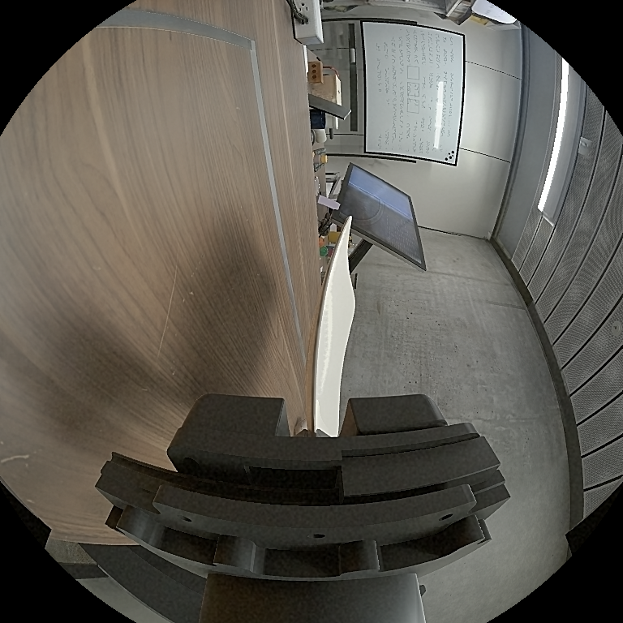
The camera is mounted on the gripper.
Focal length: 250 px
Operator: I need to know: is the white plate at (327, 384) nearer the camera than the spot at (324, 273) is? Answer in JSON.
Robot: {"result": true}
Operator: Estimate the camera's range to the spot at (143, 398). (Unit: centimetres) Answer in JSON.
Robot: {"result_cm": 15.3}
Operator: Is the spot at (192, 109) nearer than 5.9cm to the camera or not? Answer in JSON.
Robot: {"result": false}
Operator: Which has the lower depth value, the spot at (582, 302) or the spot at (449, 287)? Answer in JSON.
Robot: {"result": "spot at (582, 302)"}
